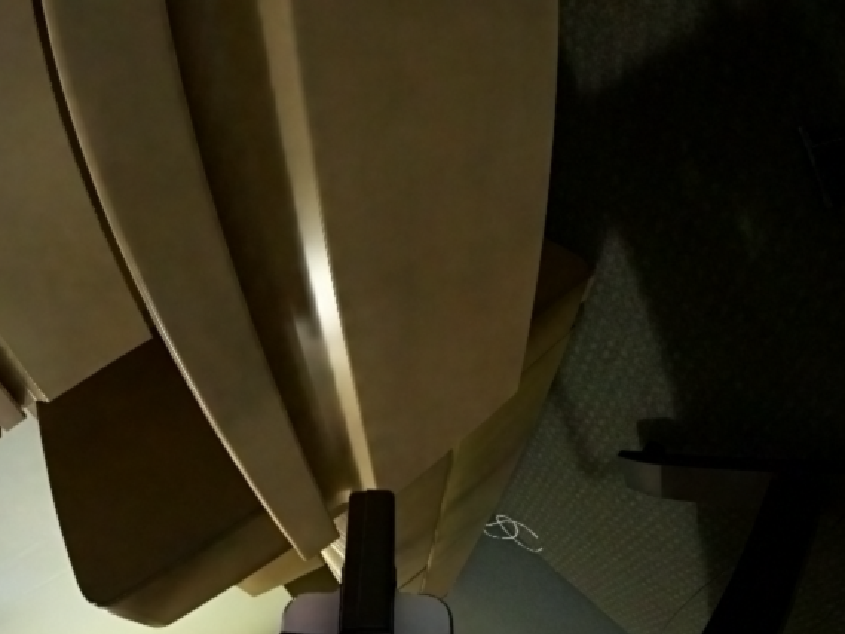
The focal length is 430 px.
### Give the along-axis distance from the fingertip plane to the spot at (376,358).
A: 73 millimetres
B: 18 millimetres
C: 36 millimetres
C: 36 millimetres

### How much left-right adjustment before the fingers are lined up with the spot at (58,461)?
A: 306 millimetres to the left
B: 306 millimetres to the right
A: 306 millimetres to the left

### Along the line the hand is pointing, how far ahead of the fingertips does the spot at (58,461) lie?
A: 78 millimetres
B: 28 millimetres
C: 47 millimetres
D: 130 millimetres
D: 130 millimetres

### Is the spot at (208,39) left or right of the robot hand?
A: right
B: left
B: left

